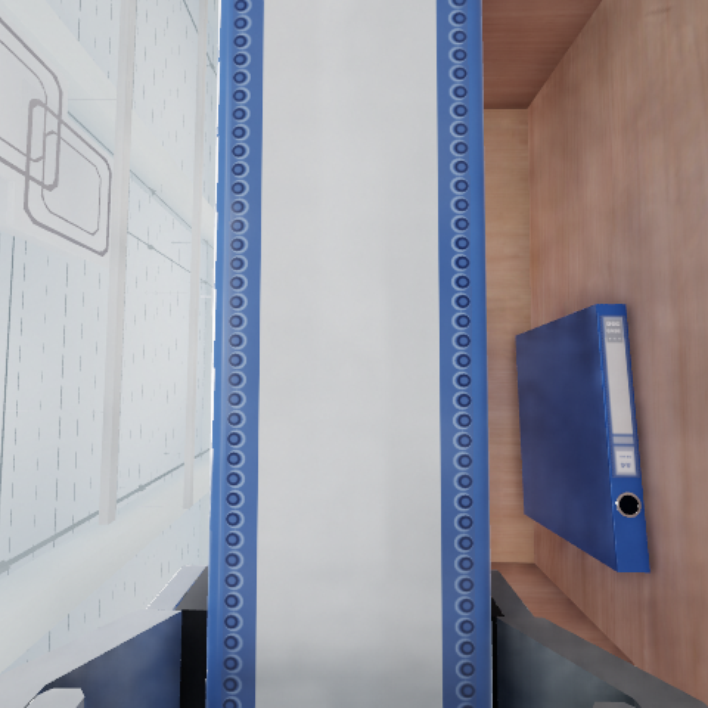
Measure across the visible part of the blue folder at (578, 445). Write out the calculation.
Real size ~ 31.3 cm
Endpoints: (566, 315), (588, 552)
Size in pixels = sqrt((588 - 566)**2 + (552 - 315)**2) = 238 px
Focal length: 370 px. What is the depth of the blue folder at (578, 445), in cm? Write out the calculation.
Depth = focal length * real size / size in pixels = 370 * 31.3 / 238 = 48.7 cm
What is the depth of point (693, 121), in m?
0.376
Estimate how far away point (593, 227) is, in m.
0.527
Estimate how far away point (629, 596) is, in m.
0.455
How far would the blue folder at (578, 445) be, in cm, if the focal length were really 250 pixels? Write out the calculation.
Depth = focal length * real size / size in pixels = 250 * 31.3 / 238 = 32.9 cm
